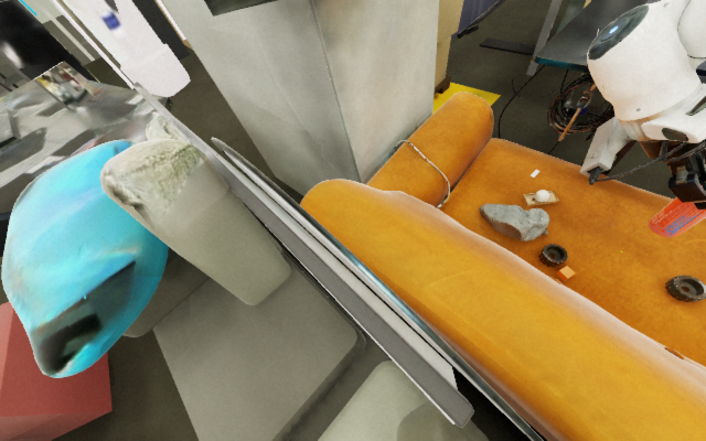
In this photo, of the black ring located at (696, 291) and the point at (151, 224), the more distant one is the black ring located at (696, 291).
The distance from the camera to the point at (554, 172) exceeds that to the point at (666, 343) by 285 mm.
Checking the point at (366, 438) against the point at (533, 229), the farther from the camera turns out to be the point at (533, 229).
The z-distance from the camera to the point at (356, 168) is 880 mm.
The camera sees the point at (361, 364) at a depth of 751 mm.
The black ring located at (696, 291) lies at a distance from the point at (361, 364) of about 830 mm.
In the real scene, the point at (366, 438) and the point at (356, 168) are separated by 705 mm, point to point.
